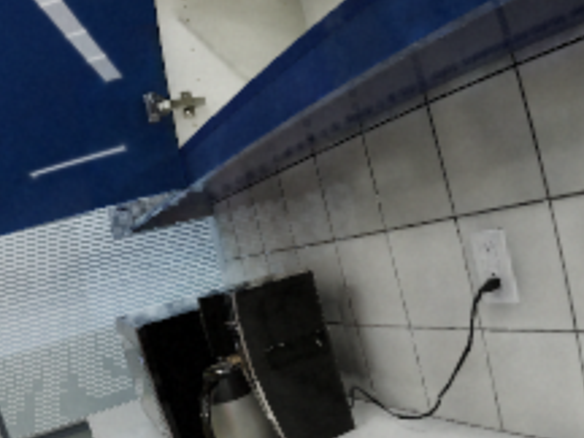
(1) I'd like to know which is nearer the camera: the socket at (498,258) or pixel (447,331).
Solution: socket at (498,258)
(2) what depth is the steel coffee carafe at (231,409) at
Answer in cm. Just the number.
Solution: 107.7
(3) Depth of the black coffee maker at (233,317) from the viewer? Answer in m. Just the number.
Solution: 1.050
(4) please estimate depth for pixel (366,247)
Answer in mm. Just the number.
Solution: 1141
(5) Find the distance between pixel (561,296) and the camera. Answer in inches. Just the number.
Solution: 28.4
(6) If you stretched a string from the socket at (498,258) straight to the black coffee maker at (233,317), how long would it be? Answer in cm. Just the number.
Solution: 51.5
